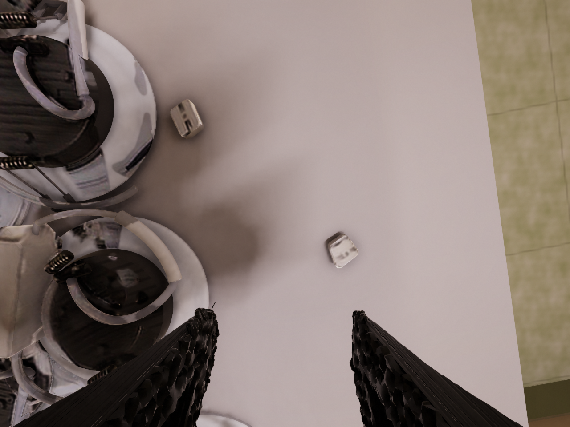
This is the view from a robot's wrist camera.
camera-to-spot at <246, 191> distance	193 millimetres.
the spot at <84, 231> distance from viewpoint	187 millimetres.
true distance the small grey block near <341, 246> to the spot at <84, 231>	180 millimetres.
